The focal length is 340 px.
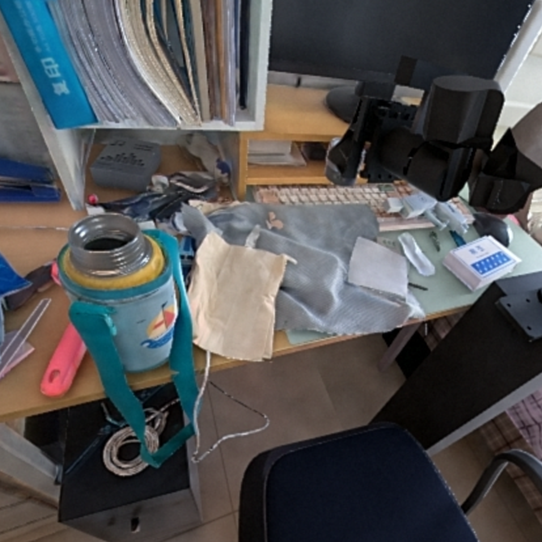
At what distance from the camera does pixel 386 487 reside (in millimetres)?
522

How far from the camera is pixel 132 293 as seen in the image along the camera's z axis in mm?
298

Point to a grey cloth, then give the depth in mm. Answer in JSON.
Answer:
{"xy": [327, 233], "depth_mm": 571}

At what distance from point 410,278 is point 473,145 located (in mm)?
244

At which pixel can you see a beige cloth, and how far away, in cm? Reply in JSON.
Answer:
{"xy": [224, 274], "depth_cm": 46.7}

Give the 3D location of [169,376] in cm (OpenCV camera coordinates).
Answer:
(-10.8, 12.2, 38.8)

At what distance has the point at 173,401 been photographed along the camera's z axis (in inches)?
25.30

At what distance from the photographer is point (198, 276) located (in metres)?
0.45

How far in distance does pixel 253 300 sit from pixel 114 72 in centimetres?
29.7

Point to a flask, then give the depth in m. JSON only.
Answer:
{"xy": [132, 327], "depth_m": 0.326}

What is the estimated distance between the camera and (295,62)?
1.837 ft

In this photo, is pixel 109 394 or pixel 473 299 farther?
pixel 473 299

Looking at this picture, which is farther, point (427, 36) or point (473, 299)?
point (427, 36)

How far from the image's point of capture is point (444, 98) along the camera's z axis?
1.055ft

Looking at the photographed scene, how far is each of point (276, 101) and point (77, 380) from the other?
1.760 ft

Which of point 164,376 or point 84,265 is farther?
point 164,376

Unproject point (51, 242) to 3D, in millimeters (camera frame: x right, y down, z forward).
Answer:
(-288, -32, 512)

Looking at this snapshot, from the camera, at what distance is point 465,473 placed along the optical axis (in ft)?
3.17

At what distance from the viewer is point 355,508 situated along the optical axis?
0.50 m

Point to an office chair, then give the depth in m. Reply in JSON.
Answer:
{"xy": [326, 537], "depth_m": 0.472}

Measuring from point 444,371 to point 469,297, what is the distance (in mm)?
163
